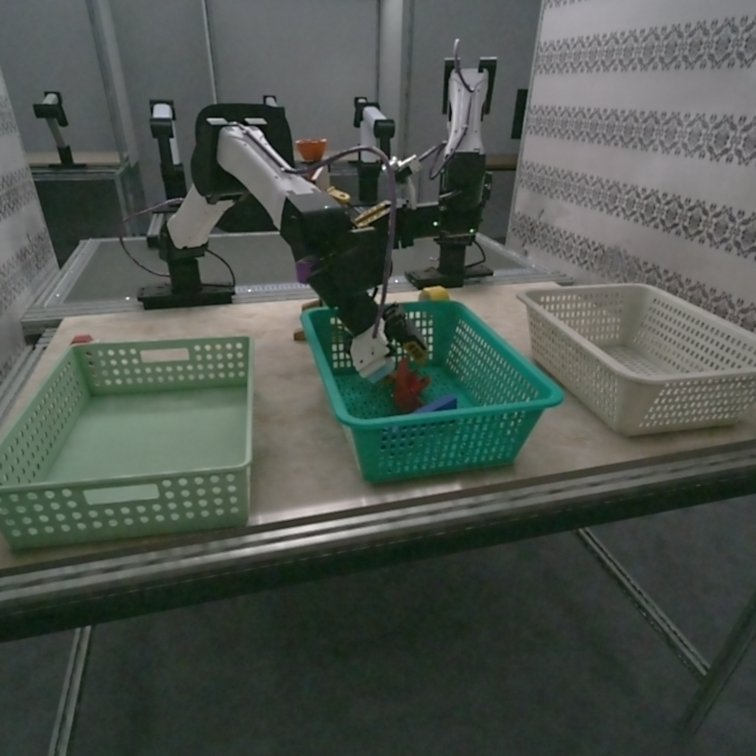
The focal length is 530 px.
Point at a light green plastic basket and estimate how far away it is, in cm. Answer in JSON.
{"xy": [134, 466], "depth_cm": 64.1}
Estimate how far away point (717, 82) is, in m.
0.903
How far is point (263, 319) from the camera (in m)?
1.066
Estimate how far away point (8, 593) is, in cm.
48.6
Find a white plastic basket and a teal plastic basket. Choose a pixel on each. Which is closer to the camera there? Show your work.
White plastic basket: at (599, 364), depth ~ 71.4 cm
Teal plastic basket: at (443, 340), depth ~ 87.5 cm
Depths: 71.4 < 87.5
Answer: white plastic basket
